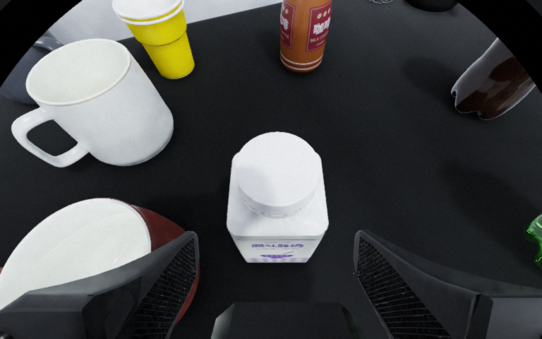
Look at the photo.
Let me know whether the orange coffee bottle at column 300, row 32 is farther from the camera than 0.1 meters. yes
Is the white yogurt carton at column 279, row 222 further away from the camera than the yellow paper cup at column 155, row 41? no
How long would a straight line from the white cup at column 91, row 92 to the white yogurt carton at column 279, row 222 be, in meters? roughly 0.264 meters
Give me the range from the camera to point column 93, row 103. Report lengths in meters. roughly 0.183 meters
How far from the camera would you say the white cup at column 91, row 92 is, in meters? roughly 0.252 meters
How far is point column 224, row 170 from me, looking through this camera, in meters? roughly 0.251 meters
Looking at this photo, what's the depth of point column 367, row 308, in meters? roughly 0.188 meters
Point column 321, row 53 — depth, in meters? roughly 0.299 meters
